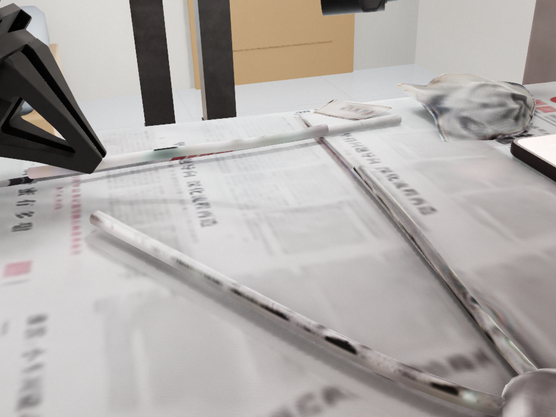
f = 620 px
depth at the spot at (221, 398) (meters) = 0.240
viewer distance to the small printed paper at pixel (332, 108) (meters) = 0.538
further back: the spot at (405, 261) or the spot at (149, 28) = spot at (149, 28)
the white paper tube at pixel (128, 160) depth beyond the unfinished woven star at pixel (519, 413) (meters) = 0.174
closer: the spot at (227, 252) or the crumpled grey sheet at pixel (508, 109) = spot at (227, 252)
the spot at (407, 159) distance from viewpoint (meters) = 0.428
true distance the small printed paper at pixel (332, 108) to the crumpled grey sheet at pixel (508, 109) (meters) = 0.144
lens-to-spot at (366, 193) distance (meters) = 0.397
